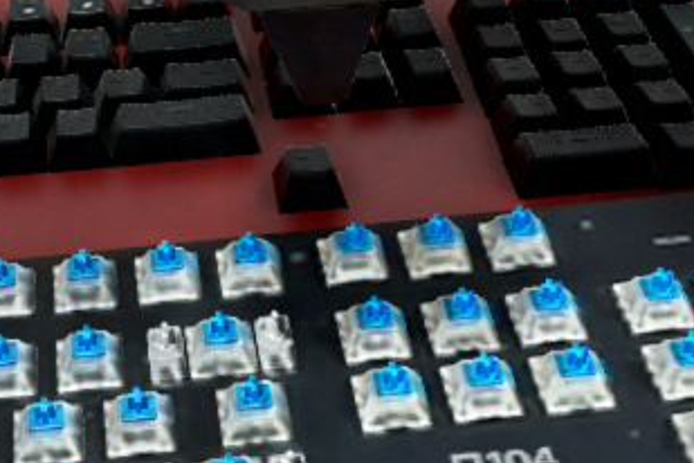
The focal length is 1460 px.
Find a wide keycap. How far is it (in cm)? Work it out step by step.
Pixel: (621, 156)
Endpoints: (505, 168), (651, 155)
Apparent span = sqrt((651 - 505)^2 + (168 - 155)^2) = 147 px
Physical span ≈ 3.7 cm
Distance from the camera = focal length * physical span / apparent span = 1460 * 3.7 / 147 = 36.7 cm
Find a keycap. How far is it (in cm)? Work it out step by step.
Pixel: (311, 189)
Endpoints: (274, 184), (340, 175)
Apparent span = sqrt((340 - 274)^2 + (184 - 175)^2) = 67 px
Physical span ≈ 1.9 cm
Distance from the camera = focal length * physical span / apparent span = 1460 * 1.9 / 67 = 41.4 cm
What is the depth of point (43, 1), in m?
0.453
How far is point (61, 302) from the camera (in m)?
0.330
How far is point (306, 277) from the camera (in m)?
0.334
